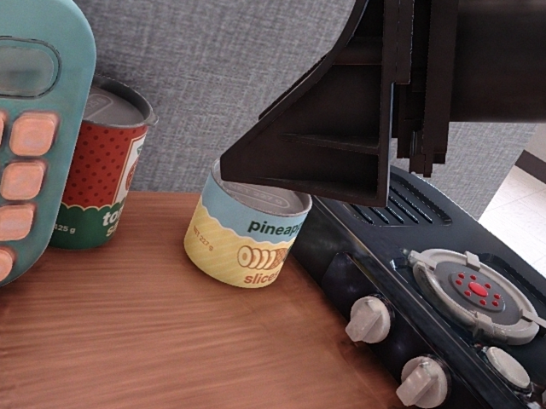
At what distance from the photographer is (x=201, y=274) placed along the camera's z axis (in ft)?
1.26

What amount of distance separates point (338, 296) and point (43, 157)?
0.20 meters

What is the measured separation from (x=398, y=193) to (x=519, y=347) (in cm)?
16.1

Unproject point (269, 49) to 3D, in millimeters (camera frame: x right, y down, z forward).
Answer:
(-3, -106, 436)

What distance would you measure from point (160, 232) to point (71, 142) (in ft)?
0.45

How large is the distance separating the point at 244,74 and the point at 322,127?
17.6 cm

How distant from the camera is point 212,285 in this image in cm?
38.0

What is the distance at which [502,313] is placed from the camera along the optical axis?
1.276 ft

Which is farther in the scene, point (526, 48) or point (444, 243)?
point (444, 243)

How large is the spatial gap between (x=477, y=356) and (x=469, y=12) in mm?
176

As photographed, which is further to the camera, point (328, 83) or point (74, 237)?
point (74, 237)

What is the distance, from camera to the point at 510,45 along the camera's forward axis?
0.866 feet

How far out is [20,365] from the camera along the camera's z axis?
278 mm

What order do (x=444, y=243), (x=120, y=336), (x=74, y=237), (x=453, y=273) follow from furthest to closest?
1. (x=444, y=243)
2. (x=453, y=273)
3. (x=74, y=237)
4. (x=120, y=336)

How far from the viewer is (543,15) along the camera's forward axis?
10.40 inches

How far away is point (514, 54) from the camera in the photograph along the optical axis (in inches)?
10.39

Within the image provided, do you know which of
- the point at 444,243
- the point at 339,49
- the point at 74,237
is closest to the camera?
the point at 339,49

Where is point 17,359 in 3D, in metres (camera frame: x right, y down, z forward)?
(-0.113, 0.069, 0.280)

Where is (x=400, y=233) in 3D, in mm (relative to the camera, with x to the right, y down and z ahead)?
(86, 19, 431)

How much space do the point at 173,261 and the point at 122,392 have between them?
0.365 ft

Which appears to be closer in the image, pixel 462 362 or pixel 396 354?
pixel 462 362

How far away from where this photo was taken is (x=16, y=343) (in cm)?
28.7

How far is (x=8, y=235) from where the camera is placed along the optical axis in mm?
285
